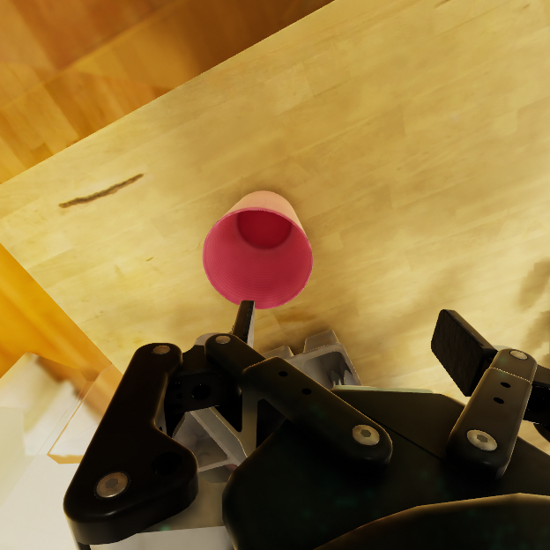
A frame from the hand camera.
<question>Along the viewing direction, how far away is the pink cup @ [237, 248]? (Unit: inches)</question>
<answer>12.0 in</answer>
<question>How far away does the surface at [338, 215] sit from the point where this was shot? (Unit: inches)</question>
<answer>12.3 in</answer>
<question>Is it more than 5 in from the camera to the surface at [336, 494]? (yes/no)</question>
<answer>no</answer>
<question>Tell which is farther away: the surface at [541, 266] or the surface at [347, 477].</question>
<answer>the surface at [541, 266]</answer>
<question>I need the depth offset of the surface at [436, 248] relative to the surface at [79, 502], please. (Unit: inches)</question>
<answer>10.4 in</answer>
